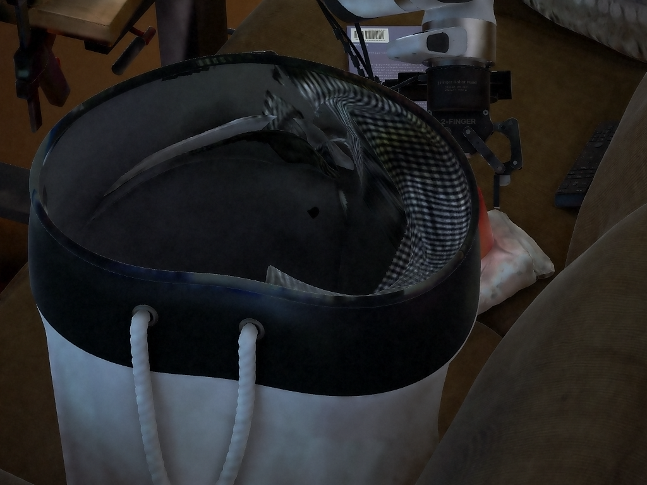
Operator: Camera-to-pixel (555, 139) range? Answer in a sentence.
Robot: I'd estimate 2.23 meters.
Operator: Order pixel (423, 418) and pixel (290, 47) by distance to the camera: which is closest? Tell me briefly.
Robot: Going with pixel (423, 418).
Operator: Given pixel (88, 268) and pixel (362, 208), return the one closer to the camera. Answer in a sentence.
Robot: That's pixel (88, 268).
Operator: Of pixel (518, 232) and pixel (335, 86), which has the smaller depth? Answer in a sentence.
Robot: The nearer one is pixel (335, 86).
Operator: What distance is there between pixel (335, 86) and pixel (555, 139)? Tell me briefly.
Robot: Around 0.68 meters.
